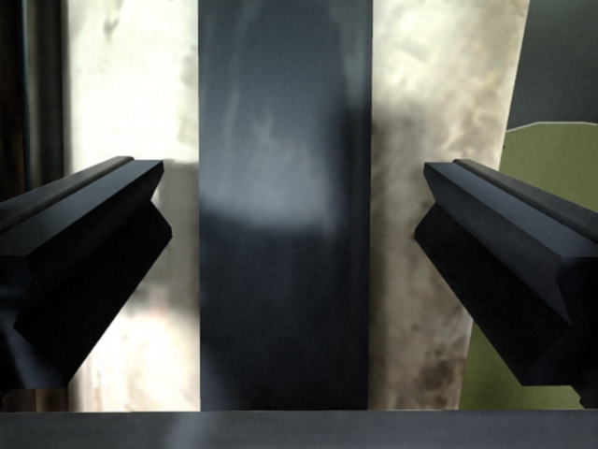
What's the length of the vector from the point at (577, 61) to the point at (137, 224)? Give it in cm. Round it. Just the number. 121
depth from camera for the point at (577, 61)
Give it in cm. Round it. Just the number. 95
Compared to the point at (135, 196), how much farther from the lens is the point at (212, 365)? Give it in cm. Round it. Just the number. 3
camera to the point at (137, 224) distance pls
Give it in cm. Round it. Just the number. 9
